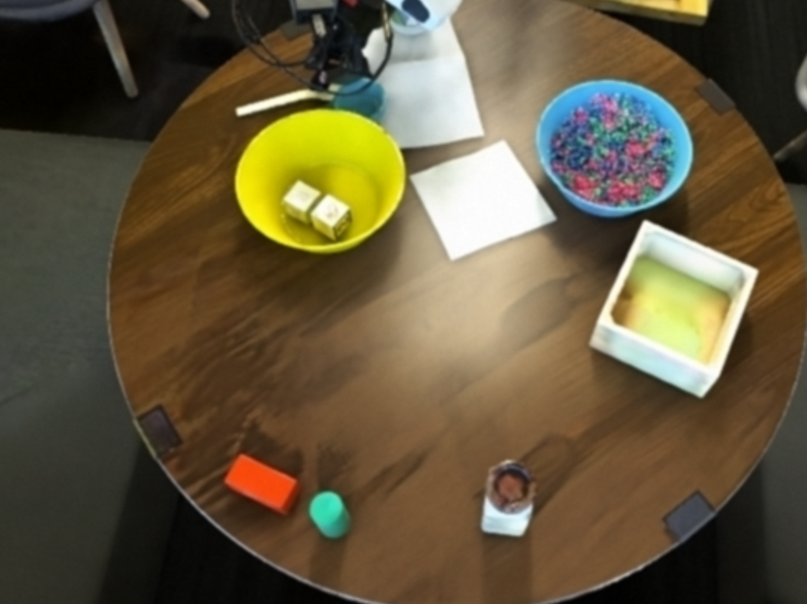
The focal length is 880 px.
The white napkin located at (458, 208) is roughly 12.5 centimetres across.
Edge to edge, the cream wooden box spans 13.0 centimetres.
